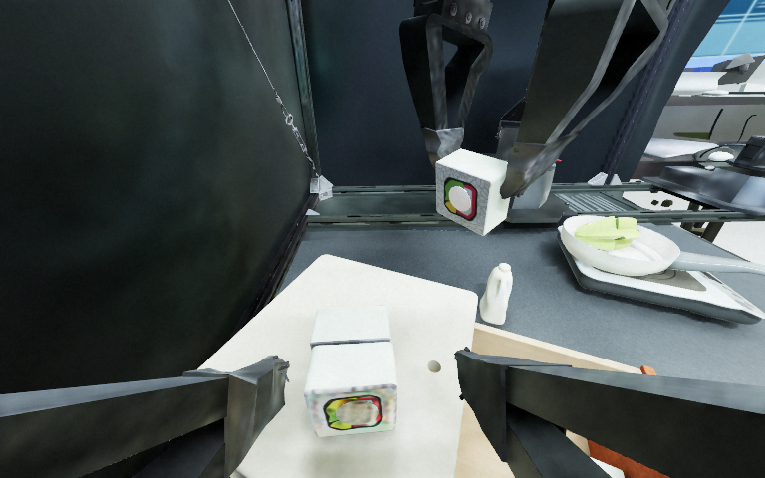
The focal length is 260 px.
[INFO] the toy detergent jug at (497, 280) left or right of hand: Right
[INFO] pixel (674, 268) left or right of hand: Right
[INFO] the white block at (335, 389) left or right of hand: Left
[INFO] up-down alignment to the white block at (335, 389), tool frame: Down: 1.1 cm
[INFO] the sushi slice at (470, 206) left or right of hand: Right
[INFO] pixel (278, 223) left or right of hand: Left
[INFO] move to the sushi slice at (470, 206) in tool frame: Right: 5.3 cm; up: 6.4 cm; forward: 5.4 cm
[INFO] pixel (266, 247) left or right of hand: Left
